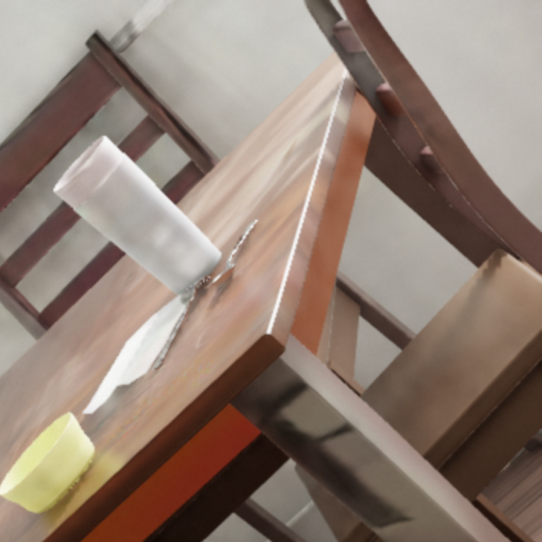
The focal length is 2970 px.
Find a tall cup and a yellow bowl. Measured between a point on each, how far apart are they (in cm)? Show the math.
Tall cup: pixel (135, 199), depth ≈ 345.8 cm
Yellow bowl: pixel (72, 446), depth ≈ 322.1 cm
Difference across the image ≈ 28.4 cm
Depth difference = 345.8 - 322.1 = 23.7 cm
Total distance = √(difference across the image² + depth difference²) = √(28.4² + 23.7²) = 37.0 cm
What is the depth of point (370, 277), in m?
4.661
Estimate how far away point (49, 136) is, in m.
4.603
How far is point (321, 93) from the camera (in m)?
3.772
